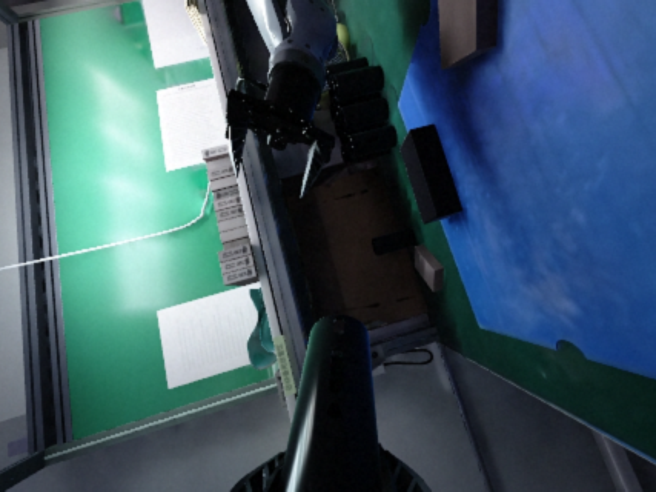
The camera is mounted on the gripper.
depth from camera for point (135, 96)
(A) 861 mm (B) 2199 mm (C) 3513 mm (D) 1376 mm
(A)
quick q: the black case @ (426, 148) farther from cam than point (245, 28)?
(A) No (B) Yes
(A)
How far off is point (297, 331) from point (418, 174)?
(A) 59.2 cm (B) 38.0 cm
(B)
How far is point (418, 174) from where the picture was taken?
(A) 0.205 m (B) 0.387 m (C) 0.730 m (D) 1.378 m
(B)
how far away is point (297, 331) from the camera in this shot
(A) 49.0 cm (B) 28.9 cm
(A)
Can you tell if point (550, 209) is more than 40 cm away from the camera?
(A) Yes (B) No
(B)
